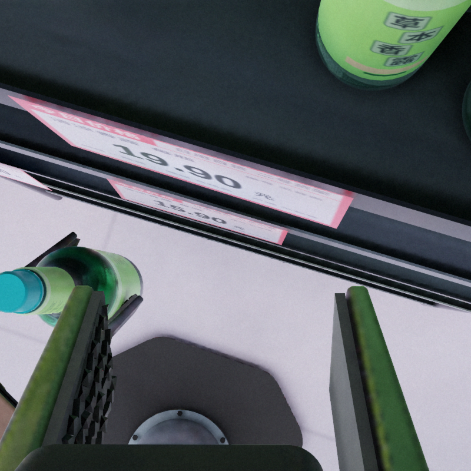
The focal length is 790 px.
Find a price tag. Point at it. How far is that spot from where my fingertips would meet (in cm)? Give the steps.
Where the fingertips would meet: pixel (221, 340), depth ≈ 15.9 cm
Price tag: pixel (272, 191), depth ≈ 34.9 cm
Forward = object depth − fingertip depth = 34.9 − 15.9 = 19.0 cm
Right of the fingertips ≈ 1.5 cm
Down from the fingertips ≈ -4.1 cm
Distance = √(forward² + right² + down²) = √(19.0² + 1.5² + (-4.1)²) = 19.5 cm
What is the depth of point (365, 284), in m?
1.48
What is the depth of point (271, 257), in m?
1.46
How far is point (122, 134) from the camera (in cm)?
31.4
